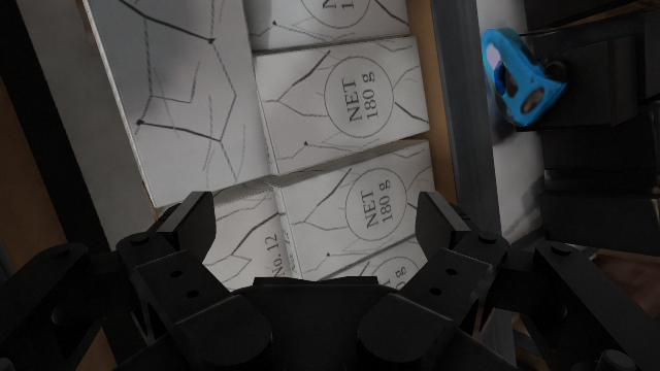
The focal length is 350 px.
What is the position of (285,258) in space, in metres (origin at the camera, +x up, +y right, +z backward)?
(-0.055, -0.034, -0.263)

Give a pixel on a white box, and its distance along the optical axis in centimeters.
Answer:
[381,89], 26.7 centimeters

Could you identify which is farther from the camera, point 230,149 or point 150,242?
point 230,149

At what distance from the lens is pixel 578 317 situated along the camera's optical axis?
0.260ft

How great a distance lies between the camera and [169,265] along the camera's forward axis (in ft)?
0.264

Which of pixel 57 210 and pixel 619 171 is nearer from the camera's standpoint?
pixel 57 210

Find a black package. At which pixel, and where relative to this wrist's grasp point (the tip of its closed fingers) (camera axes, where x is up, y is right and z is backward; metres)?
(606, 83), offset (0.234, 0.619, -0.622)

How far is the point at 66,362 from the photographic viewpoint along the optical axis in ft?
0.276

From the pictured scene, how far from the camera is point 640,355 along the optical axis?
0.064 m

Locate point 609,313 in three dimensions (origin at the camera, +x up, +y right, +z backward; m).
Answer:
(-0.027, 0.060, -0.075)

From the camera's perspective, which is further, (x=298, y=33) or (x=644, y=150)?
(x=644, y=150)

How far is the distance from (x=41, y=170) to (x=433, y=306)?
575 mm

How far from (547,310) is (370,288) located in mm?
55

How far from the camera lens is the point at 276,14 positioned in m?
0.227

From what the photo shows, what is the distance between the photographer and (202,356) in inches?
2.12

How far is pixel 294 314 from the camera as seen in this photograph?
0.244 ft

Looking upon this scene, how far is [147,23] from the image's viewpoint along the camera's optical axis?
17.9 centimetres

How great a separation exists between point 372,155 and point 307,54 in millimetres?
94

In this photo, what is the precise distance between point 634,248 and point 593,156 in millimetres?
259
